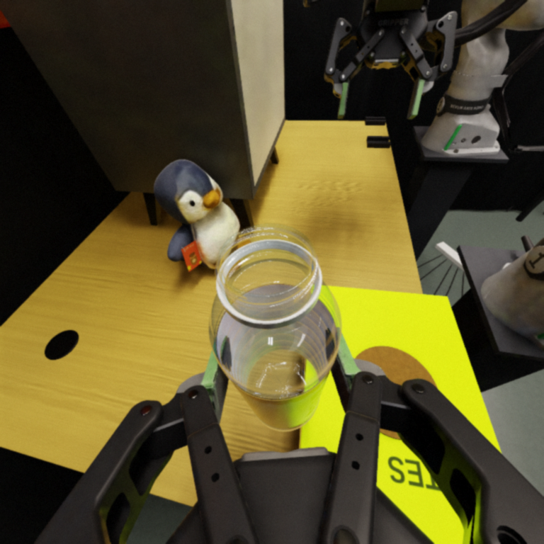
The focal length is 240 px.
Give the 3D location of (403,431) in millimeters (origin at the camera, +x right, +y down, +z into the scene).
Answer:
(56, 68, 101)

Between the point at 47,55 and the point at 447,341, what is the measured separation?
67.2 cm

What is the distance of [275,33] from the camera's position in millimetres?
502

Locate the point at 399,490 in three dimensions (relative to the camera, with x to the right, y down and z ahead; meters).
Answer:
(0.107, 0.183, 0.201)

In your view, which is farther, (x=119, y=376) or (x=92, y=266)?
(x=92, y=266)

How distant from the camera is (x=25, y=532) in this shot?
625 millimetres

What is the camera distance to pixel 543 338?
1.240 ft

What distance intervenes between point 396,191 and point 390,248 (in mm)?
227

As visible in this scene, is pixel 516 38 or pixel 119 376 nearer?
pixel 119 376

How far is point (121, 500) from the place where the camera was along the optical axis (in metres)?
0.08

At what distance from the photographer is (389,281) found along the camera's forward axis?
0.48m

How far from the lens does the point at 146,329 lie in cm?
44.6

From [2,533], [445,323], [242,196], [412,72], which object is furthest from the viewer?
[2,533]

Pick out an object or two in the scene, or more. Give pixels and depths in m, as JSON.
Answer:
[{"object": "clear plastic bottle", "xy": [263, 322], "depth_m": 0.079}]

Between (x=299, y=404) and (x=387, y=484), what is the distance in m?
0.16

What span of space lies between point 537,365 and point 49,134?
116.5 centimetres

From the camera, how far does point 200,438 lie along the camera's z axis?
8.3 cm

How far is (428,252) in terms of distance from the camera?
4.919 feet
